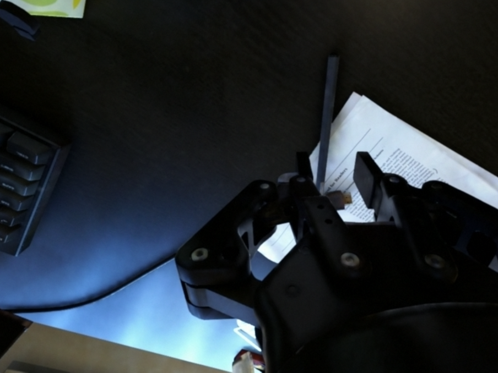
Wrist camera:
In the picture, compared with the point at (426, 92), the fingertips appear lower.
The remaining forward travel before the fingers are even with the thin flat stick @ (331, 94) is 2.3 inches.
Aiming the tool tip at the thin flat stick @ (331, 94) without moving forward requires 0.3 inches right and 1.4 inches up.
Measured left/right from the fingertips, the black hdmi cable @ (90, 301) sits 12.3 inches left.
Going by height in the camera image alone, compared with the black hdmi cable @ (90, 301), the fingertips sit higher.
